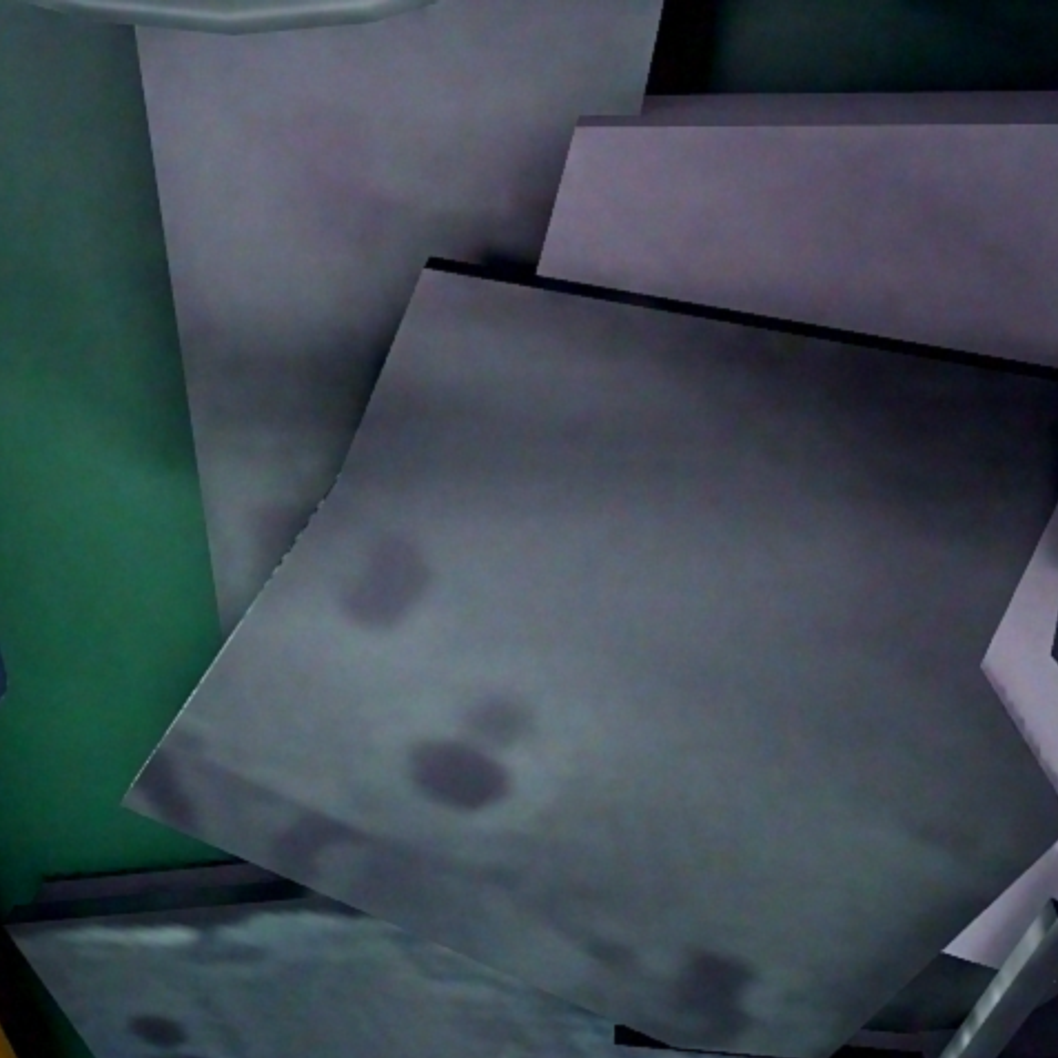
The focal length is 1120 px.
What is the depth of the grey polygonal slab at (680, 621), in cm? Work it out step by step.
True size ≈ 6.8 cm
Opposite edges: (339, 472), (1050, 783)
Size in pixels = √((1050 - 339)² + (783 - 472)²) = 776 px
Distance from the camera = focal length × true size / size in pixels = 1120 × 6.8 / 776 = 9.8 cm
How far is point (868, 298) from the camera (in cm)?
8.2
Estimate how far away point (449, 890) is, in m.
0.117
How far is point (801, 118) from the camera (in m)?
0.078
